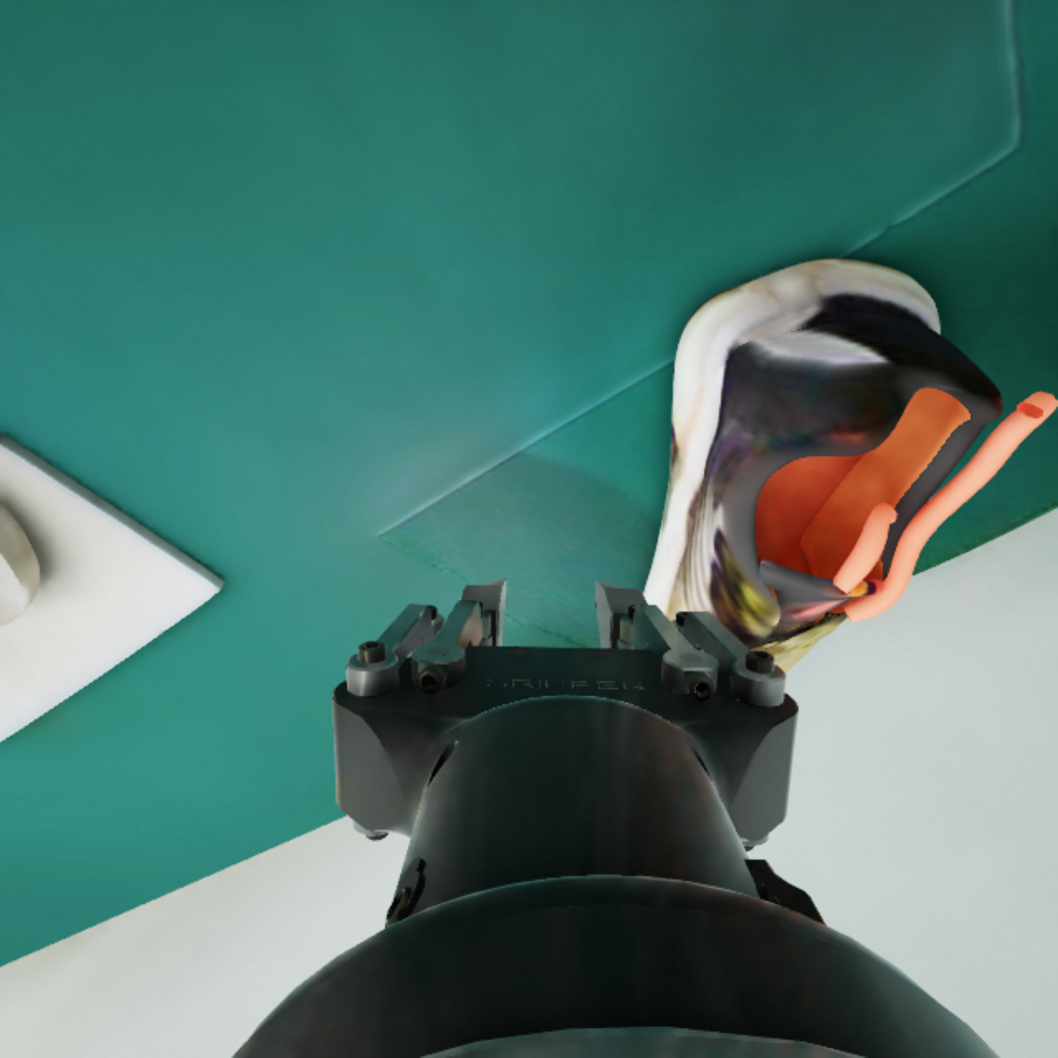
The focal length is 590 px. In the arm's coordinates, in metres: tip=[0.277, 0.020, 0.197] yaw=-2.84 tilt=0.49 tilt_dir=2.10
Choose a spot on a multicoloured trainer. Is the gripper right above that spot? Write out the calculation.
Multicoloured trainer: at (807, 493)
Going straight down, the gripper lands at: (523, 452)
Gap right in the image ≈ 0.145 m
Gap up in the image ≈ -0.012 m
Image right, in the arm's axes = (cos(yaw), sin(yaw)) = (cos(-2.84), sin(-2.84)) = (-0.955, -0.297)
Image up, in the arm's axes = (-sin(yaw), cos(yaw)) = (0.297, -0.955)
Move = gap right · image right + gap up · image up = 0.145 · (-0.955, -0.297) + (-0.012) · (0.297, -0.955) = (-0.142, -0.032) m
Target = tip + move = (0.277, 0.020) + (-0.142, -0.032) = (0.135, -0.012) m
Length of the move = √((-0.142)² + (-0.032)²) = 0.146 m
Lined up (within 0.02 m)? 0.146 ≥ 0.02, so no
